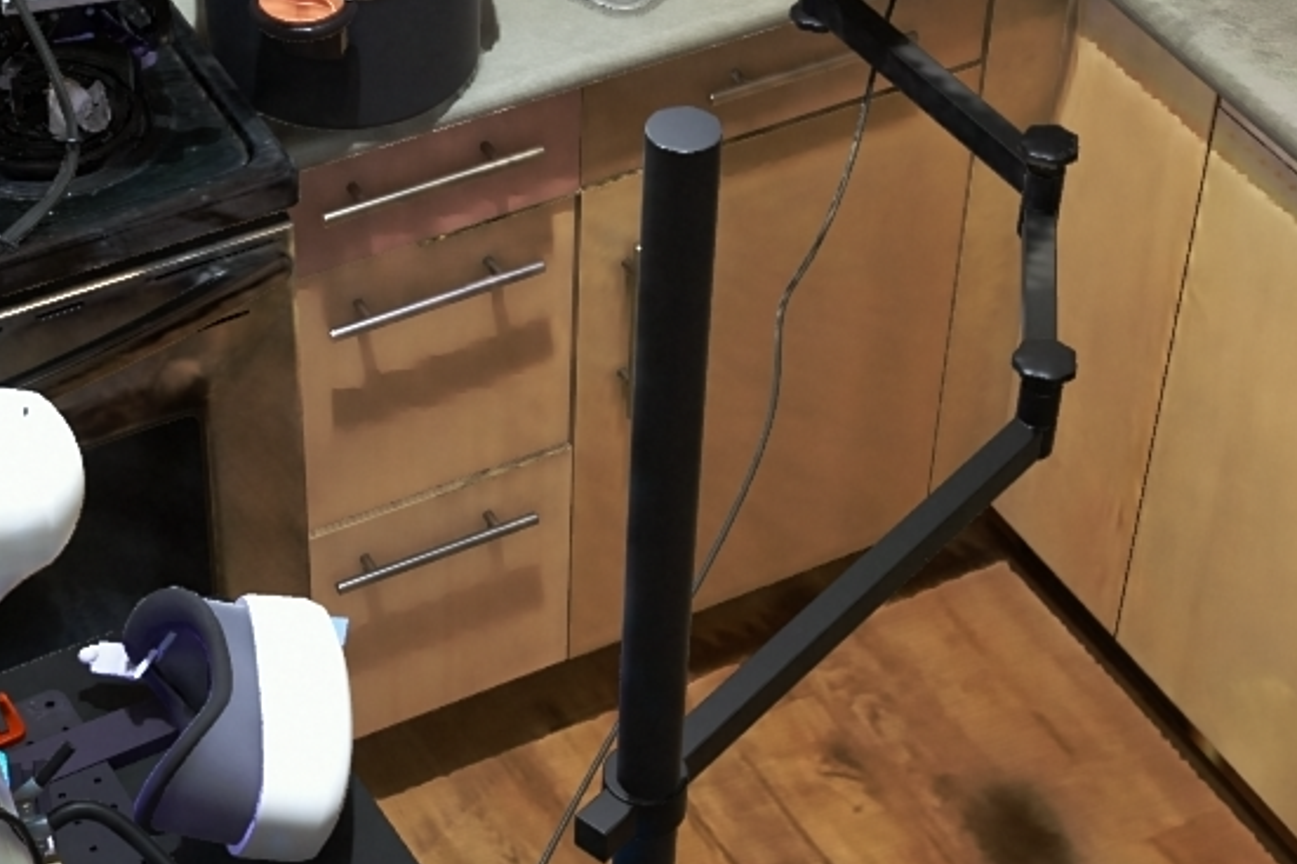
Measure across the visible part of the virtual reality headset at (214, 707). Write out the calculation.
True size ≈ 15.4 cm
Endpoints: (202, 840), (224, 602)
Apparent size = √((224 - 202)² + (840 - 602)²) = 239 px
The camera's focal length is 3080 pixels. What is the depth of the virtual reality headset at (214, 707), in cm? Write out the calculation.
Distance from the camera = focal length · true size / apparent size = 3080 · 15.4 / 239 = 198.5 cm
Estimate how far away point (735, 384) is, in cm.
287.1
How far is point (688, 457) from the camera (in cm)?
134.1
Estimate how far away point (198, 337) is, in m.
2.355
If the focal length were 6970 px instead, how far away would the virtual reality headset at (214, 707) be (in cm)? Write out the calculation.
Distance from the camera = focal length · true size / apparent size = 6970 · 15.4 / 239 = 449.1 cm
